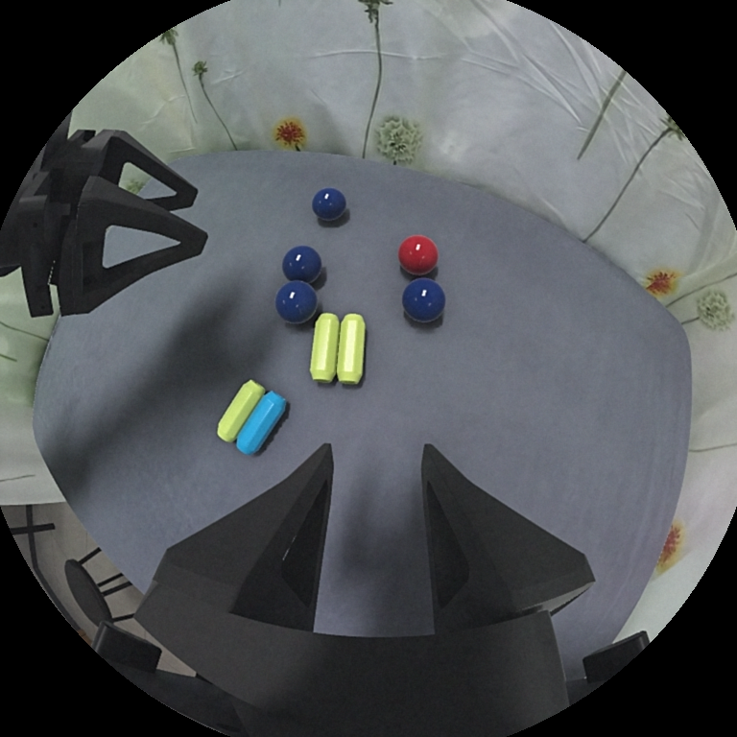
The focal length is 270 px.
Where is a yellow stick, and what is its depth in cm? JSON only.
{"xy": [324, 324], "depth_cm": 19.8}
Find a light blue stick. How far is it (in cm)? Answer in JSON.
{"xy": [254, 433], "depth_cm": 18.1}
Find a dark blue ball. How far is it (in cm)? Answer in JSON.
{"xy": [326, 205], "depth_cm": 21.8}
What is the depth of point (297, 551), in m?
0.077
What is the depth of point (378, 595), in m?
0.166
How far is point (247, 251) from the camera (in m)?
0.241
